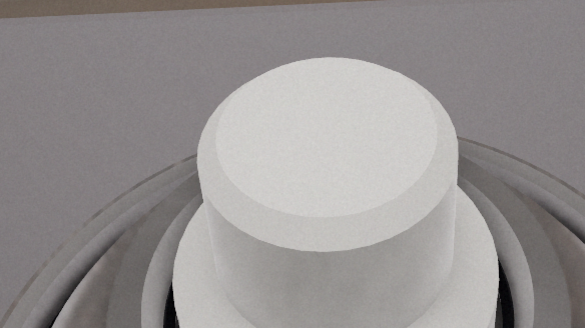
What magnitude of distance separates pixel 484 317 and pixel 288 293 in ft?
0.044

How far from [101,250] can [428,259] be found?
46 mm

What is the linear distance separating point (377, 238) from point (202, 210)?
19mm

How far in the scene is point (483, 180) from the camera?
0.061 meters

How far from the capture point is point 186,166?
0.086m

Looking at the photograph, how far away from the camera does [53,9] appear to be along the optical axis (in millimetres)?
469

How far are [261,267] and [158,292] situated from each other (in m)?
0.017

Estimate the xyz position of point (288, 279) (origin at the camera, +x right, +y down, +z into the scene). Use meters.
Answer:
(0.000, 0.006, 0.043)

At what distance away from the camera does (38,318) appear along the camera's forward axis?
3.03 inches

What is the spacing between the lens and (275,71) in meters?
0.048

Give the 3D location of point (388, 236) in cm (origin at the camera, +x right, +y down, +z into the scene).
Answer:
(0.5, 0.4, 4.1)

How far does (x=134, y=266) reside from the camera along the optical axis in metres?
0.058

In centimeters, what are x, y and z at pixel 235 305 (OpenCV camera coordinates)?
(-0.3, 0.8, 4.9)

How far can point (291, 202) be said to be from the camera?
4.1 centimetres

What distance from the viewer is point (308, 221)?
0.133 feet

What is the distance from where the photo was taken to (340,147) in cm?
4.4
